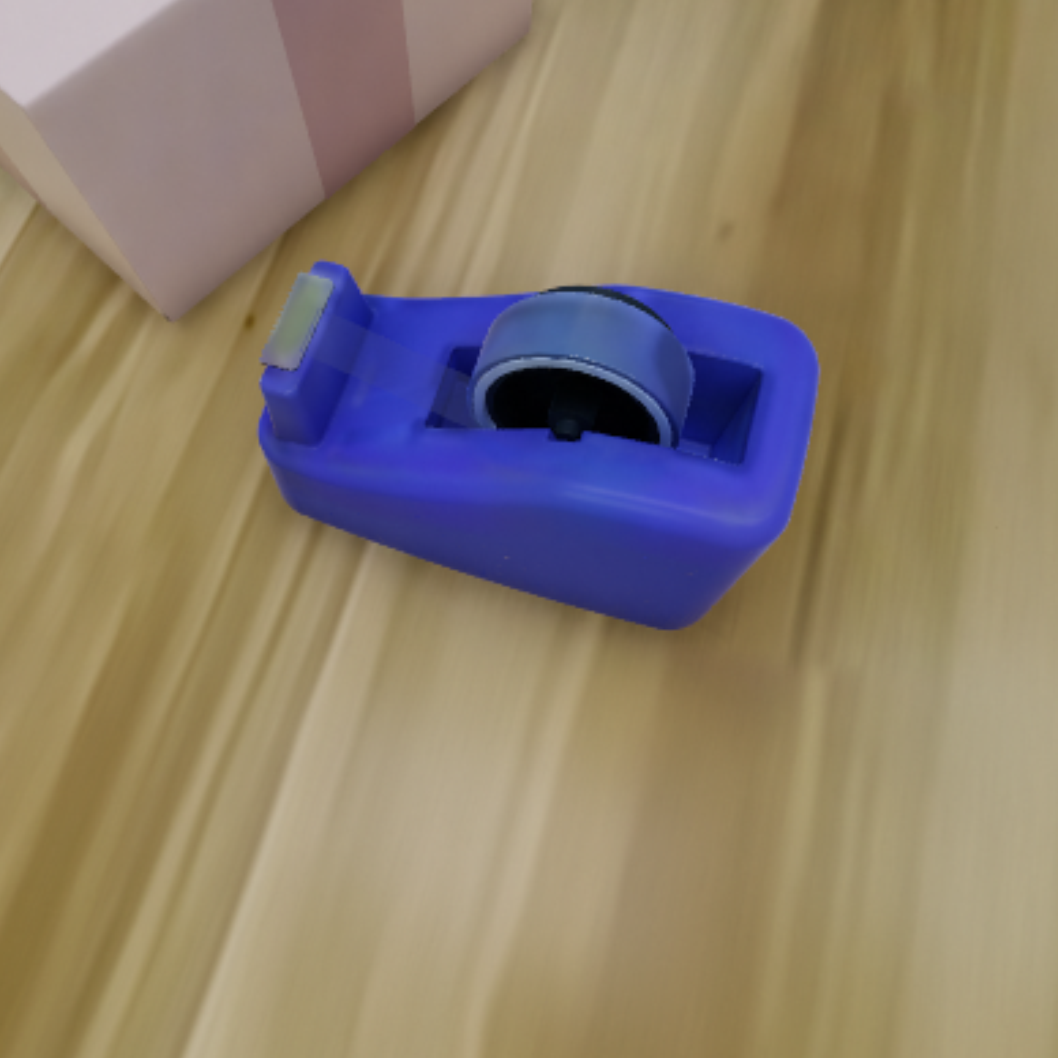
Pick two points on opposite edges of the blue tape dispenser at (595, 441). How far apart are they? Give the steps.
Physical size ≈ 10.8 cm
Edge pixels: (259, 357), (795, 491)
Size in pixels = √((795 - 259)² + (491 - 357)²) = 552 px
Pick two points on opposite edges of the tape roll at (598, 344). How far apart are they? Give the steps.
Physical size ≈ 3.8 cm
Edge pixels: (480, 357), (692, 371)
Size in pixels = √((692 - 480)² + (371 - 357)²) = 212 px
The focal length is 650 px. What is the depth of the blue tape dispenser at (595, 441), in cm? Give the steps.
Depth = focal length · physical size / size in pixels = 650 · 10.8 / 552 = 12.7 cm
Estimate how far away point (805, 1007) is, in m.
0.139
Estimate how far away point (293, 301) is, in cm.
13.8
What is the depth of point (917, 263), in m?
0.187
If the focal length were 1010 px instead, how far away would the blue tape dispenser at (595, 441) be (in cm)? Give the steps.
Depth = focal length · physical size / size in pixels = 1010 · 10.8 / 552 = 19.8 cm
